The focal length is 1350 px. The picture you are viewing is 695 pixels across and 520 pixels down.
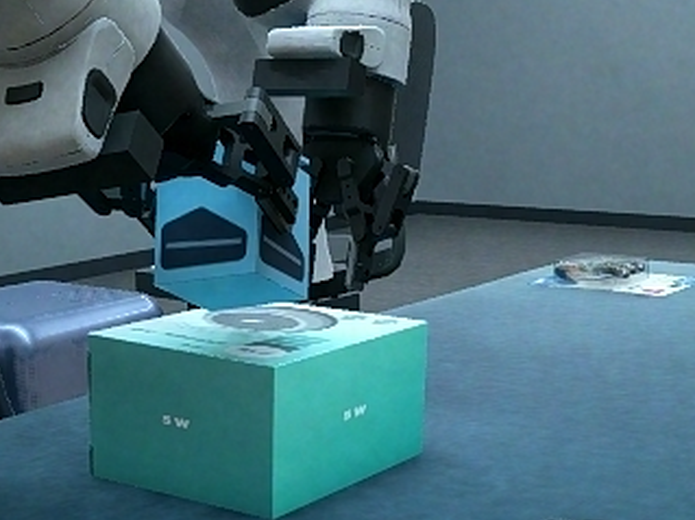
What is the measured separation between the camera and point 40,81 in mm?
640

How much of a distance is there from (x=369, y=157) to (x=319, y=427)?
31.9 centimetres

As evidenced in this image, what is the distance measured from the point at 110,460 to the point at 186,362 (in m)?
0.10

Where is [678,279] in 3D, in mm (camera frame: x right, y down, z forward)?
(387, 23, 1566)

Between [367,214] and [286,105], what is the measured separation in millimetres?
403

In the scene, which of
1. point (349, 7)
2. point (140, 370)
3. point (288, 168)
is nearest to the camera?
point (288, 168)

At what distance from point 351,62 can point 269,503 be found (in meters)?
0.38

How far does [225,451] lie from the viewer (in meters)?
0.82

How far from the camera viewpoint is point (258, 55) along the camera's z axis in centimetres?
144.8

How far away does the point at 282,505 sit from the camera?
2.659 ft

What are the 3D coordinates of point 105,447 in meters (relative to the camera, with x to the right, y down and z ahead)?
(-0.158, 0.123, 0.887)

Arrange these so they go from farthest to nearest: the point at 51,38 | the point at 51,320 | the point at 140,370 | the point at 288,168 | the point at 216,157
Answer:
the point at 51,320 → the point at 140,370 → the point at 216,157 → the point at 288,168 → the point at 51,38

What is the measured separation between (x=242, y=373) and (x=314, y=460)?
75 mm

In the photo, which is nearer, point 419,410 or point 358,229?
point 419,410

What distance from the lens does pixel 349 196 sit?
1.09 m

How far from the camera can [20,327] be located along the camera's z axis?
1276 millimetres

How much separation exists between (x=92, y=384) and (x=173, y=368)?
0.254 ft

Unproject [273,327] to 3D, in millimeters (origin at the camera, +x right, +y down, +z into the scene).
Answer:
(-49, 45, 898)

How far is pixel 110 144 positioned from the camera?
2.115 ft

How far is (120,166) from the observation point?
0.65 meters

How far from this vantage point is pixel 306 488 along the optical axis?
0.83 metres

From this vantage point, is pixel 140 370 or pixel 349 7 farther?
pixel 349 7

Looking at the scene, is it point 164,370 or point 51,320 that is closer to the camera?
point 164,370
